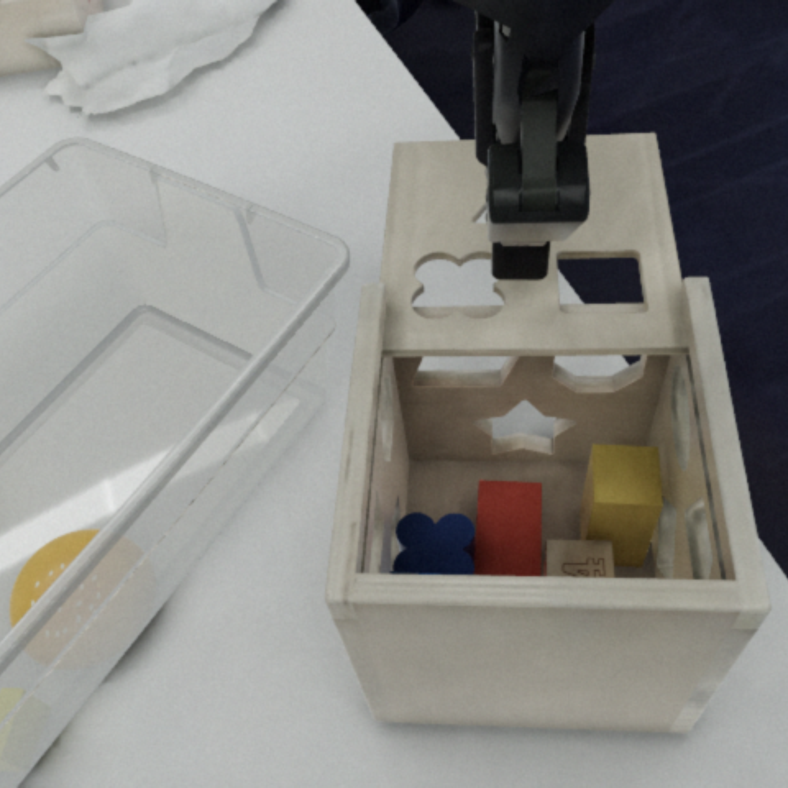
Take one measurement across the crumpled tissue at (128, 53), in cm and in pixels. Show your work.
Real size ≈ 19.0 cm
Endpoints: (52, 79), (269, 7)
Apparent size = √((269 - 52)² + (79 - 7)²) = 229 px
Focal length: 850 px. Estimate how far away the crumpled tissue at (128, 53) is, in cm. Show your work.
Distance = focal length · real size / apparent size = 850 · 19.0 / 229 = 70.5 cm
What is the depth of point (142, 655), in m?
0.417
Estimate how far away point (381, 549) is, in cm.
34.4
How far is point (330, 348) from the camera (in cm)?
52.0
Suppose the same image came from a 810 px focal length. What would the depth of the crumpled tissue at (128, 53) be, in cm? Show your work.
Distance = focal length · real size / apparent size = 810 · 19.0 / 229 = 67.2 cm
